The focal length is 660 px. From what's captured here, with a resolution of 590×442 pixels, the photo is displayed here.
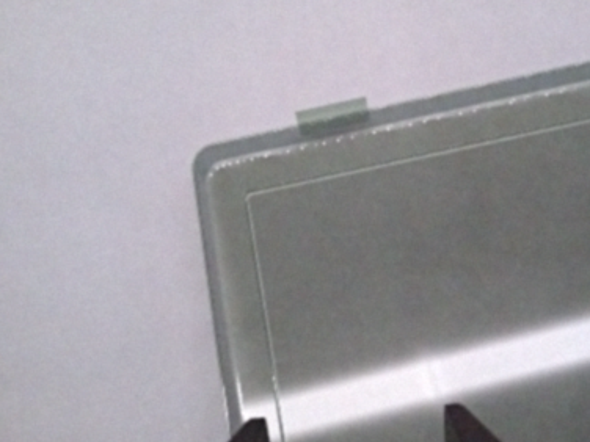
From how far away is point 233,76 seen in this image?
8.04 inches

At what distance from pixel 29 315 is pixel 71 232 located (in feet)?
0.089

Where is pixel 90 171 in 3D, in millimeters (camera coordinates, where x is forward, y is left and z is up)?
(206, 61, 15)

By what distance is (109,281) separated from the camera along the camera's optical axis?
0.655 feet

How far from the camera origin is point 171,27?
20.9 cm

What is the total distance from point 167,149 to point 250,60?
3.7 centimetres

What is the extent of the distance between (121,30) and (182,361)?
4.10 inches

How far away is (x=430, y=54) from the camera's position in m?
0.197

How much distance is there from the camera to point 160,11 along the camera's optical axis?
0.210 m

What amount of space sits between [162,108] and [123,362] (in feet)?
0.251

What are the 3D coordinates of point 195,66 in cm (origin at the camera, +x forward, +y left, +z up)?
(20.6, 3.0, 4.8)

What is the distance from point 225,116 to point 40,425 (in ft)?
0.342

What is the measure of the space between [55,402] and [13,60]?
10.6 cm

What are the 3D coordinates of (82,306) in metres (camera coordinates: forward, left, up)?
(0.200, 0.062, -0.025)

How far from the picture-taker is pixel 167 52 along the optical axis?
208 millimetres

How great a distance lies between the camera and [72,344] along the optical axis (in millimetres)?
198

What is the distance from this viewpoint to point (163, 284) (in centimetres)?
19.7

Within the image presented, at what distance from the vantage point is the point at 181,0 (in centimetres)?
21.0
